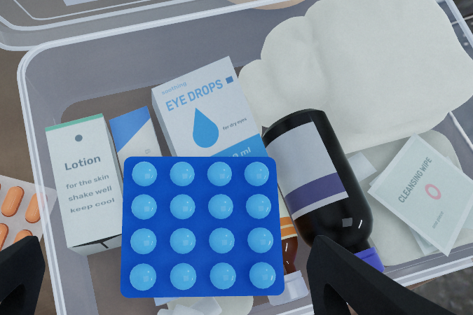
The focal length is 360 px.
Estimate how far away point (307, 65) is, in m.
0.189
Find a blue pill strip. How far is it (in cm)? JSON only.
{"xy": [235, 203], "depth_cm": 17.1}
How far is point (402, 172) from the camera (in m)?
0.198
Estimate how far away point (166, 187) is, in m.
0.171
